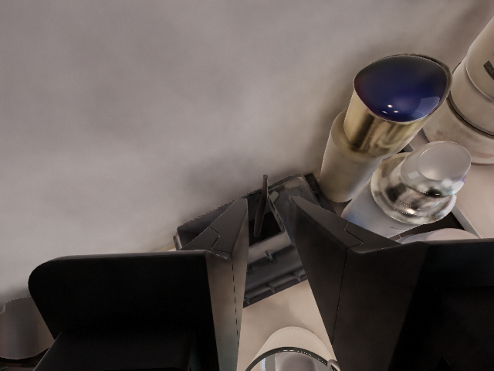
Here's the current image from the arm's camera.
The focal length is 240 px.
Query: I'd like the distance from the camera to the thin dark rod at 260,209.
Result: It's 158 mm away.
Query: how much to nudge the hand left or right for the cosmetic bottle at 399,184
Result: I'd say 75 mm to the right.
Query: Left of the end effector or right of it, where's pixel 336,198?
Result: right
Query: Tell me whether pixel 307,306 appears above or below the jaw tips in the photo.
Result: Pixel 307,306 appears below the jaw tips in the photo.
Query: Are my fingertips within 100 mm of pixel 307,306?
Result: nope
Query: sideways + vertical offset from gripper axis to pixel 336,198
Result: Shift 89 mm to the right and 59 mm down.
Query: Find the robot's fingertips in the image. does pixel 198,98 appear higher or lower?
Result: In the image, pixel 198,98 appears higher than the robot's fingertips.
